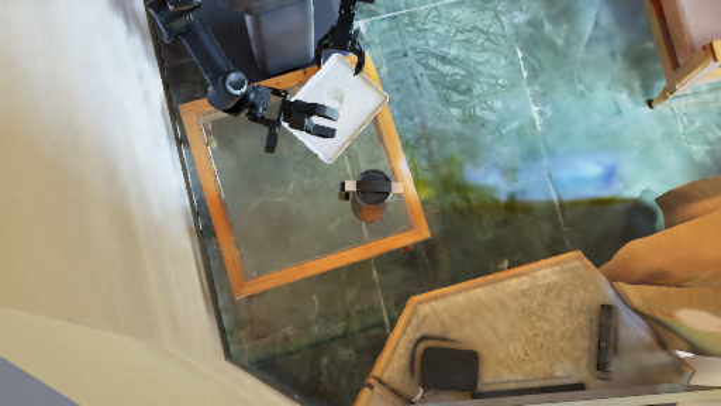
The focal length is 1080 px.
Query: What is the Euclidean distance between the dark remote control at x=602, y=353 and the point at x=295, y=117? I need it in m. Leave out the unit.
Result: 1.02
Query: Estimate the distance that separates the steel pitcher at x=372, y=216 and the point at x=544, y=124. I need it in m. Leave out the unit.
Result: 0.88
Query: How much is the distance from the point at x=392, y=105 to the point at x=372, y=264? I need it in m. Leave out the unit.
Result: 0.55
